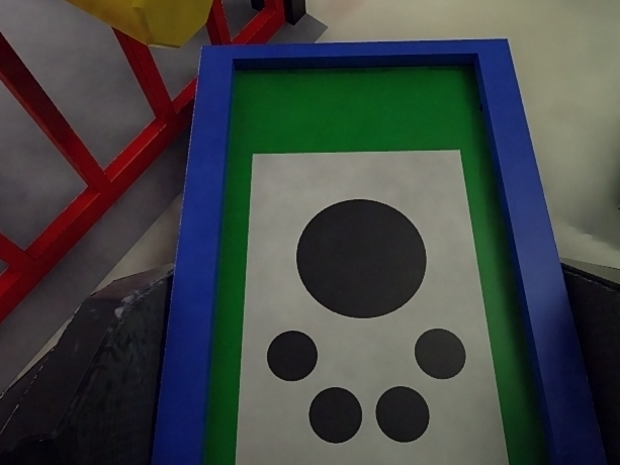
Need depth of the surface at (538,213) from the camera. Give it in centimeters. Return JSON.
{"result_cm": 9.5}
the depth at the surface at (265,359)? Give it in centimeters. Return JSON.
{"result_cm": 8.9}
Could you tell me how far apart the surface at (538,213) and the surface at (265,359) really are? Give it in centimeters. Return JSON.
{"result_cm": 5.7}
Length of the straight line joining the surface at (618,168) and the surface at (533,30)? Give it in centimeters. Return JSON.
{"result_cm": 5.1}
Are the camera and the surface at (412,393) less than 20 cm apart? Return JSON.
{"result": true}
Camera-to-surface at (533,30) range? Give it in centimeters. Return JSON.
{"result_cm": 15.1}
